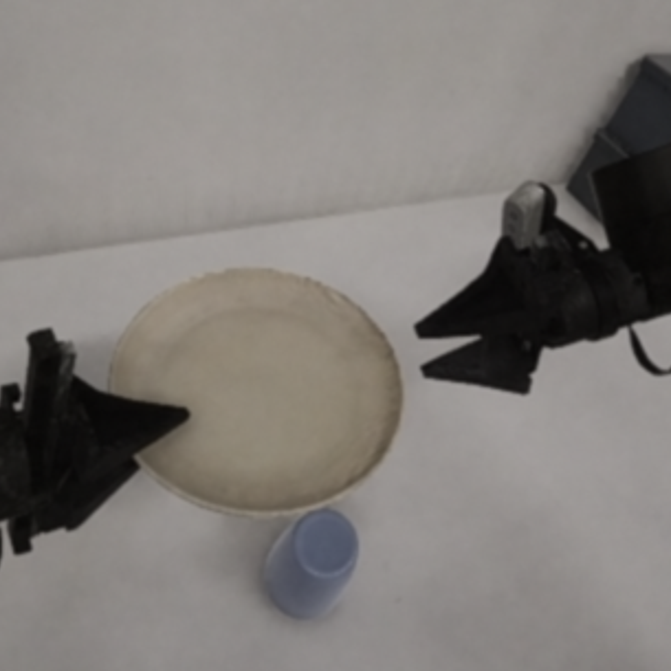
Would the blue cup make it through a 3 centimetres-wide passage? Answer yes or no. no
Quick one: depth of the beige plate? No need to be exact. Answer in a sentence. It's roughly 34 centimetres from the lens.
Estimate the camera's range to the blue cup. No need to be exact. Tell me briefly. Estimated at 40 centimetres.
